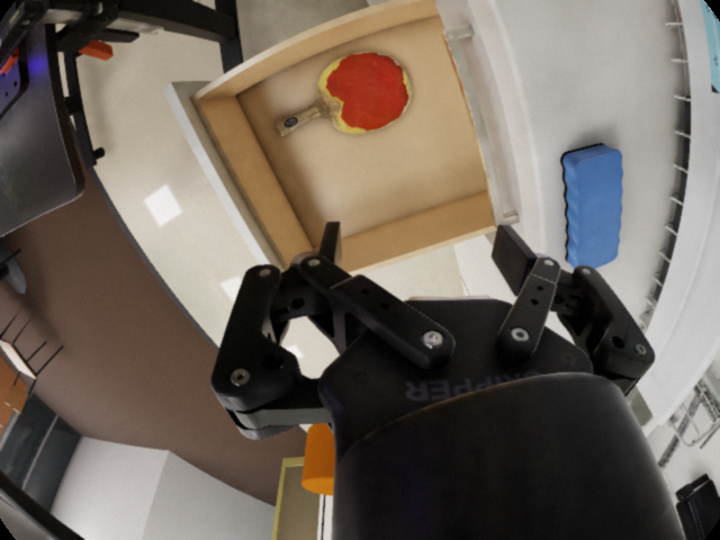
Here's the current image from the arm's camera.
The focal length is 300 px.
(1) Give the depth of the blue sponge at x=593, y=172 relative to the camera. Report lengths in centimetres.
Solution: 16.8cm.
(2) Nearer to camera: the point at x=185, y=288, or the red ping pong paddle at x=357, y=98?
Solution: The red ping pong paddle at x=357, y=98.
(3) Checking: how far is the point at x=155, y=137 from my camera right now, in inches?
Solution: 36.6in.
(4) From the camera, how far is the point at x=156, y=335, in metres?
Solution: 1.546m.
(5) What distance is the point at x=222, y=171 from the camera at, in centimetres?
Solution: 40.6cm.
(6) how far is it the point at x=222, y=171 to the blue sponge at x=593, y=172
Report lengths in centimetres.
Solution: 45.5cm.
